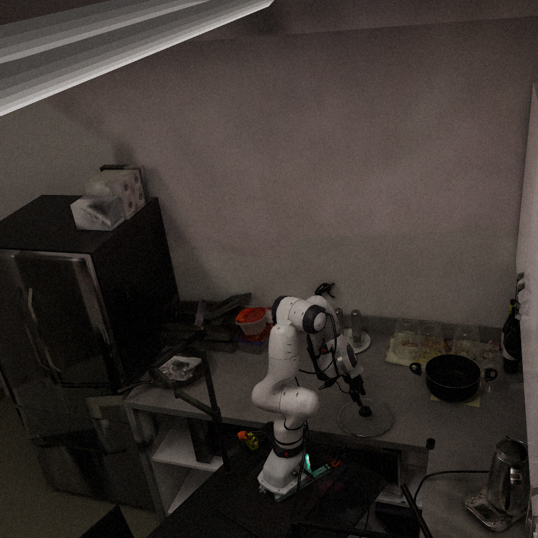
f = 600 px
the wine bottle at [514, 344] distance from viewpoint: 2.7 m
